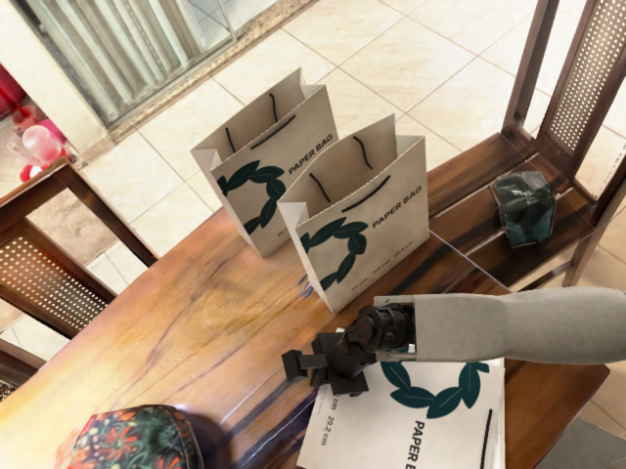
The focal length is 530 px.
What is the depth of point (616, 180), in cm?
122.3
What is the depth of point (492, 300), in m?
0.704
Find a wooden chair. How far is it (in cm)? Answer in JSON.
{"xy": [52, 176], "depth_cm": 92.0}
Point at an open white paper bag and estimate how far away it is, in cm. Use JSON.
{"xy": [372, 223], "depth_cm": 84.6}
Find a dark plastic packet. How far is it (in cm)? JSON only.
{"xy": [523, 191], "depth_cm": 132.4}
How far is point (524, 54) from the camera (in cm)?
132.2
